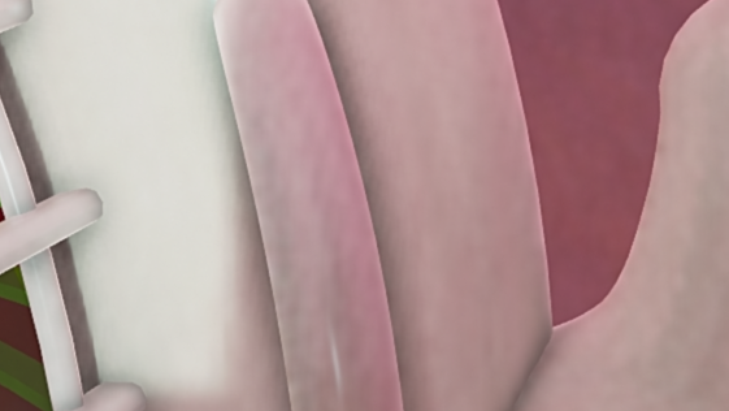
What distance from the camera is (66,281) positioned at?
0.110 m

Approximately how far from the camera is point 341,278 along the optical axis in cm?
8.2

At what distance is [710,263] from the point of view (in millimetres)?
107

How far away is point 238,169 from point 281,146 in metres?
0.020

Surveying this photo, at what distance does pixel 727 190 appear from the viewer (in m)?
0.106

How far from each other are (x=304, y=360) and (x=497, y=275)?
0.110ft

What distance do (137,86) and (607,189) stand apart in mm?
245

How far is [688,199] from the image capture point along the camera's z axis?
10.8cm

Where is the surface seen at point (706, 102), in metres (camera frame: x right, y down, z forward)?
(0.023, -0.007, 0.108)

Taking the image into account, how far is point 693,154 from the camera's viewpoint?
0.108 metres

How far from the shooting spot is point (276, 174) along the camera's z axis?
84mm

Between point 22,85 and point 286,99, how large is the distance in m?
0.028

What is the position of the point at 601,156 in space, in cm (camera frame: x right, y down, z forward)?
(5.1, -1.0, 33.6)

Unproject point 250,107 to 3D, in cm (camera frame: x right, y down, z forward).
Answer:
(-0.6, -0.5, 8.7)

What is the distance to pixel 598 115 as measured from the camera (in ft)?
1.080

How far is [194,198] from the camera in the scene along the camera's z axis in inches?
4.15

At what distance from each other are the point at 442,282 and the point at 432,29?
18 mm
